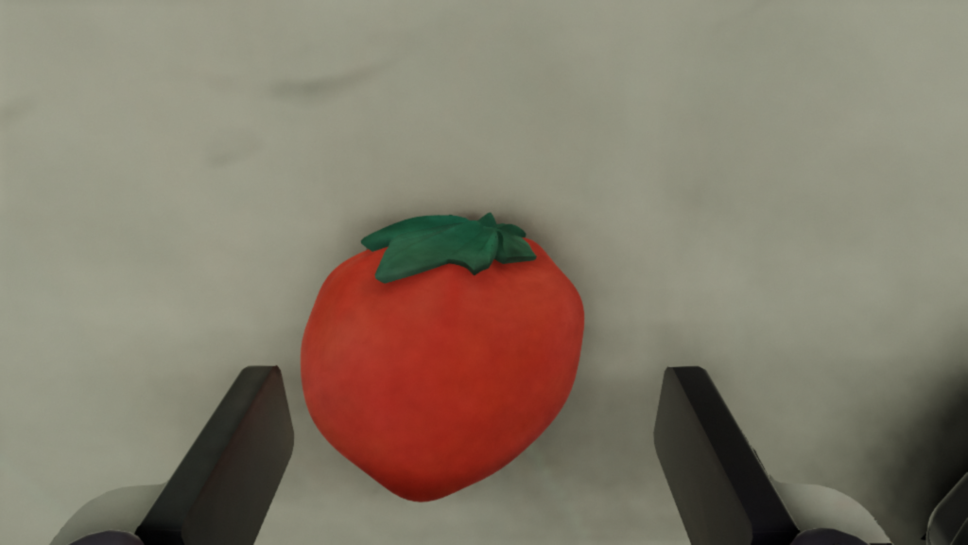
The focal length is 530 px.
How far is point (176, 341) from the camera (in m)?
0.138
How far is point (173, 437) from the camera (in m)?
0.153
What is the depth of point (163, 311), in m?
0.134
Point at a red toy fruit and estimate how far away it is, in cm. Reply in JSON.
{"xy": [400, 339], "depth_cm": 8.3}
